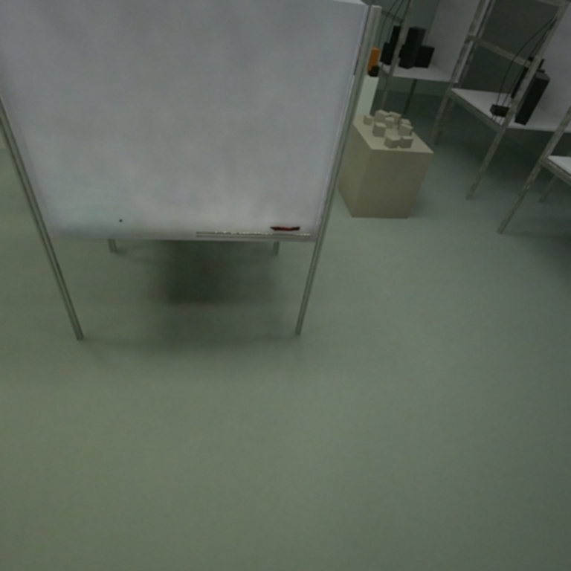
Looking through the camera, point (250, 390) is about 2.1 meters away.
Measured in 3D, the distance from point (147, 400) to point (48, 332) is 0.7 meters.
Point (29, 320) is at a depth of 2.3 meters.
